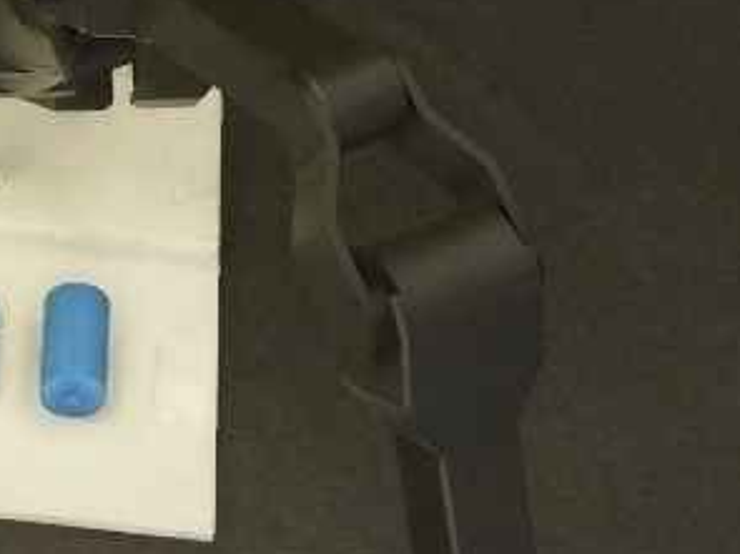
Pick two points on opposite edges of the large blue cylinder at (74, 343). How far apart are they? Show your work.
Actual span ≈ 6.6 cm
Edge pixels: (72, 418), (77, 283)
Apparent span = √((77 - 72)² + (418 - 283)²) = 135 px
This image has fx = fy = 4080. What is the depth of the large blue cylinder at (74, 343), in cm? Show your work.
Depth = focal length × actual span / apparent span = 4080 × 6.6 / 135 = 199.5 cm
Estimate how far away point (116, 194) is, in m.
2.040
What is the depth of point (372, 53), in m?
1.634
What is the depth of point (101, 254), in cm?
203.1
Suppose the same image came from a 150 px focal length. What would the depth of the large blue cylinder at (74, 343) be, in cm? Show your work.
Depth = focal length × actual span / apparent span = 150 × 6.6 / 135 = 7.3 cm
